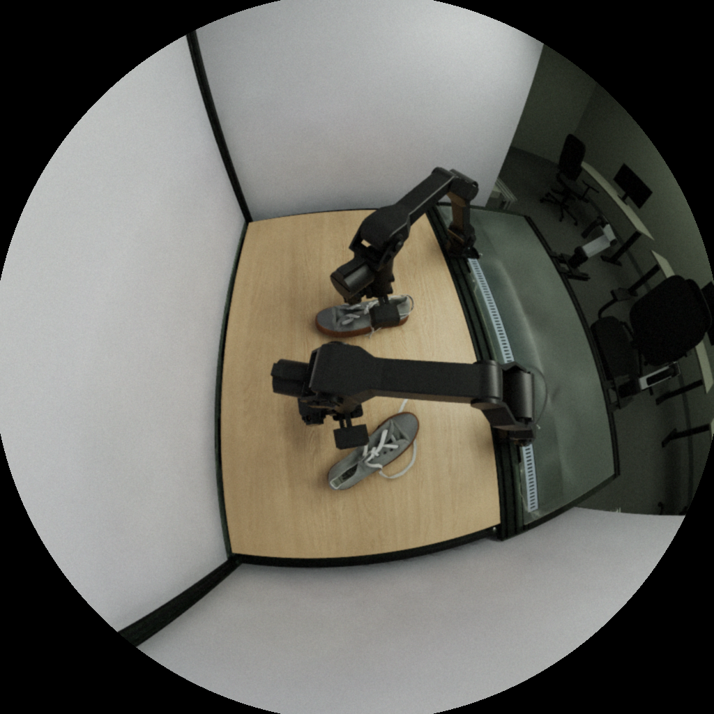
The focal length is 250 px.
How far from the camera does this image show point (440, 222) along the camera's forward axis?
0.860m

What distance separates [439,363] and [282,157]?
877 mm

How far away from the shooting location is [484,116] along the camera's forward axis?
504 mm

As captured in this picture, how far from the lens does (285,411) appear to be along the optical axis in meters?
0.603

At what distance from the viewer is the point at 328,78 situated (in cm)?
40.4

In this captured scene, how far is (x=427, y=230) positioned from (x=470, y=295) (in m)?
0.308

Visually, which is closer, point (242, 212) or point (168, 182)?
point (168, 182)

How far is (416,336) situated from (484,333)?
217 millimetres

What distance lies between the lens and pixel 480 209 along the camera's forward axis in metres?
0.901

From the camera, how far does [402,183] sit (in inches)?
32.09

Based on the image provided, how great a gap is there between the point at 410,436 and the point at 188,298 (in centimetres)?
62.3

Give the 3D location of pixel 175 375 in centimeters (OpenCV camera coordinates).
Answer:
(-39.0, 4.0, 44.1)

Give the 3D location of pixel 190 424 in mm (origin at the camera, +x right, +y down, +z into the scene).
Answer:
(-381, 153, 472)

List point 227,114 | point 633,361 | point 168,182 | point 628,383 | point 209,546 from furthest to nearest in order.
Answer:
1. point 633,361
2. point 628,383
3. point 227,114
4. point 209,546
5. point 168,182

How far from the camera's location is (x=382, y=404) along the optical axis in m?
0.611

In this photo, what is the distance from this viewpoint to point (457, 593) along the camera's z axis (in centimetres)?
30.6

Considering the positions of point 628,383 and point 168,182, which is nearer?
point 168,182
